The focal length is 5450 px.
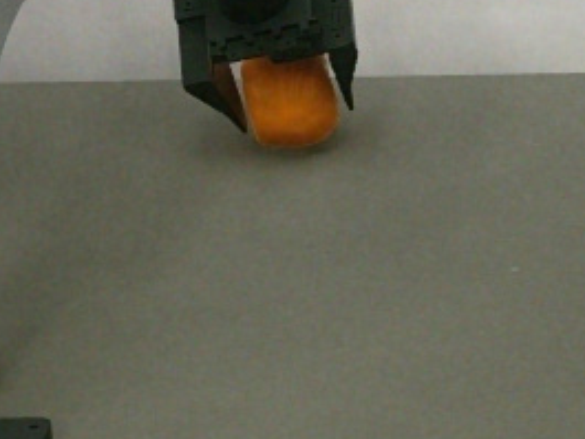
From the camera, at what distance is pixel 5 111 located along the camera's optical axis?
4.00 metres

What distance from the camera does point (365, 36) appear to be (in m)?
4.00

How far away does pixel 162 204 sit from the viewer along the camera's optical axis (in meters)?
3.78

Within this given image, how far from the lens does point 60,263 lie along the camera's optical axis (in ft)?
12.09

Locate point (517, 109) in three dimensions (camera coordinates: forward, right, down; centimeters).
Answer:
(390.5, 16.1, -7.9)

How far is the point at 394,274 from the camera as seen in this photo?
11.846 feet

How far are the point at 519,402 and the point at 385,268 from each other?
26.8 centimetres

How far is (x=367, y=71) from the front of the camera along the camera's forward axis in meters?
4.01

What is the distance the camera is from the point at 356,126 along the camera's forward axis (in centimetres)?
389.8

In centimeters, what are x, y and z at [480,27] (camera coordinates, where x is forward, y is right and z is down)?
(397.9, 13.7, -14.0)

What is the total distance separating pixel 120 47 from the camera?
4.04 meters

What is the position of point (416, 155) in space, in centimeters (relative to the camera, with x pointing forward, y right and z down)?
(383.0, 8.7, -4.5)

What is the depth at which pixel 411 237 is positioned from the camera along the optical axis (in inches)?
144.69
